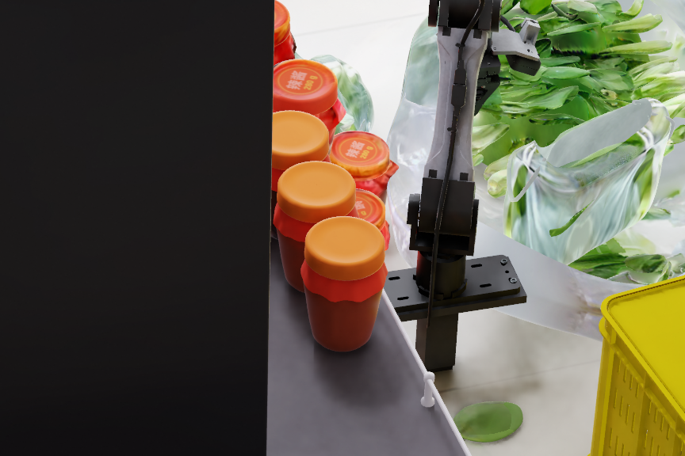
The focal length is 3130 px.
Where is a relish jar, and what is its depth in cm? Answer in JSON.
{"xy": [352, 263], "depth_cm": 331.4}
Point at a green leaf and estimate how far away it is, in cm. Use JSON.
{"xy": [480, 419], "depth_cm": 399.8}
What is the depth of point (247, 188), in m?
2.92
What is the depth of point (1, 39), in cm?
272.3
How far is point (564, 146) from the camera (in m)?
4.26
